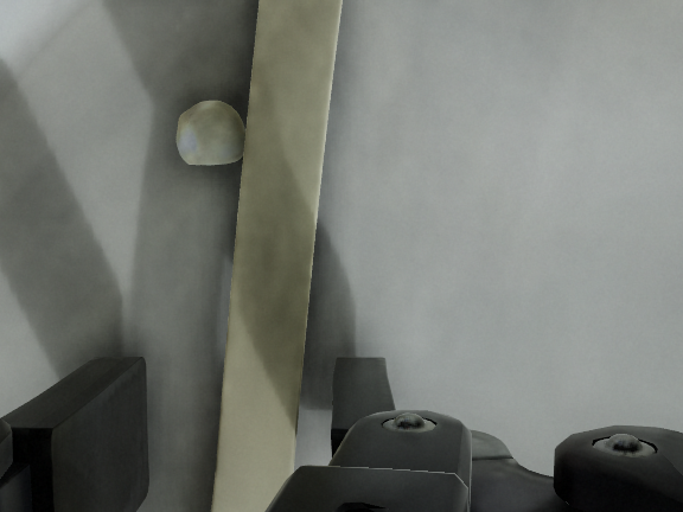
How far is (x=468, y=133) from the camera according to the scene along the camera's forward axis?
0.120 metres

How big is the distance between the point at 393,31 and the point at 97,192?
51mm

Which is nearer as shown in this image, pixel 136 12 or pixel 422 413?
pixel 422 413

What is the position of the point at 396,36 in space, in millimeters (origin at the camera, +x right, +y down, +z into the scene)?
(8, -33, 119)

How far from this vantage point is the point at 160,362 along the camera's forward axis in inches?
4.87

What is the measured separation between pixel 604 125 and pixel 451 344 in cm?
4.1

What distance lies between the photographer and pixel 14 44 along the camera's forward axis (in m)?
0.119

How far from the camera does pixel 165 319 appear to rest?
4.85 inches

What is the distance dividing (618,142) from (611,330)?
29 mm

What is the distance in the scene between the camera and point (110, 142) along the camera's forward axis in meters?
0.121

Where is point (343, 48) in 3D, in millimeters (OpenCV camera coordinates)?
(0, -32, 119)

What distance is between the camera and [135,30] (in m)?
0.120

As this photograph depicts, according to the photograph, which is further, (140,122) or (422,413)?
(140,122)

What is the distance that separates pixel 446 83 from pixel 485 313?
3.6cm

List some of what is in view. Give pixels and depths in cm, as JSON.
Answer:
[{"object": "beige spoon", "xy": [275, 165], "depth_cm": 11.1}, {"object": "popcorn crumb", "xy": [222, 126], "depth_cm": 11.2}]

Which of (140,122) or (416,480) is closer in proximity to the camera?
(416,480)

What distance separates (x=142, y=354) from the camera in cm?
12.4

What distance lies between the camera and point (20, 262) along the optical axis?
0.123 meters
